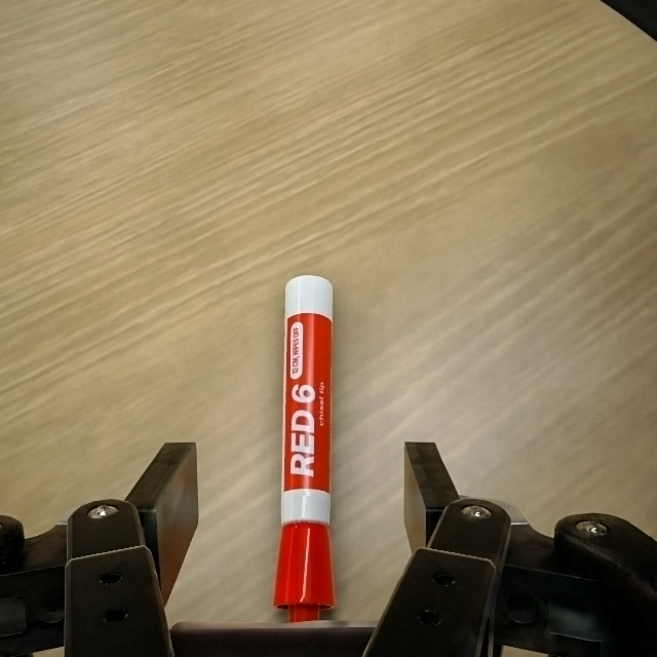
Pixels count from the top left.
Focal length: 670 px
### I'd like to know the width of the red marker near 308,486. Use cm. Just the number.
1.7

